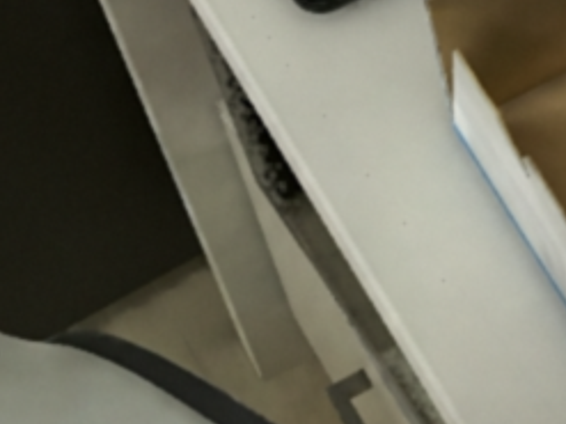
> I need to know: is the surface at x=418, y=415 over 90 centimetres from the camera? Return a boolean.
true
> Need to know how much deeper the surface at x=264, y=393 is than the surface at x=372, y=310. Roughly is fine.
about 67 centimetres
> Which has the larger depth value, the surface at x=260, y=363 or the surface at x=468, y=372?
the surface at x=260, y=363
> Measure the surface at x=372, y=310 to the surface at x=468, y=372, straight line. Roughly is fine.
about 33 centimetres
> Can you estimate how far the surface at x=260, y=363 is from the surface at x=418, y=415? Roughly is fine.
about 56 centimetres
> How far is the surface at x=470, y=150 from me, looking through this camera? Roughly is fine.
about 151 centimetres
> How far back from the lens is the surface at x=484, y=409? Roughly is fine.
about 144 centimetres
